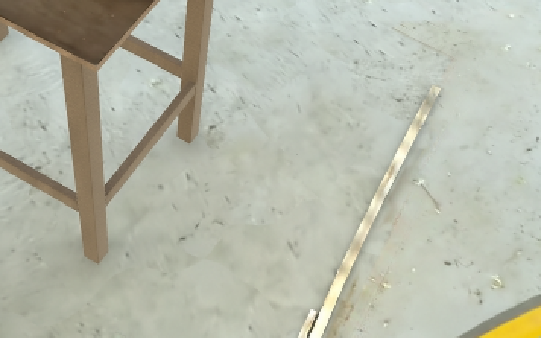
How far does the surface at x=134, y=322 lie from the point of view of this shot? Answer: around 1.7 meters
Tell me the distance between the camera and the surface at x=341, y=166. Answer: around 2.0 meters
camera to the surface at x=132, y=178 distance pls Answer: around 1.8 meters
Camera-to-surface at x=198, y=226 range? Answer: around 1.8 meters
What is the distance between the camera and the surface at x=515, y=113? Answer: around 2.1 meters
From where this photo was taken, how far away is the surface at x=350, y=130? Answer: around 2.0 meters
I'd like the distance from the camera to the surface at x=265, y=188. Answer: around 1.9 meters
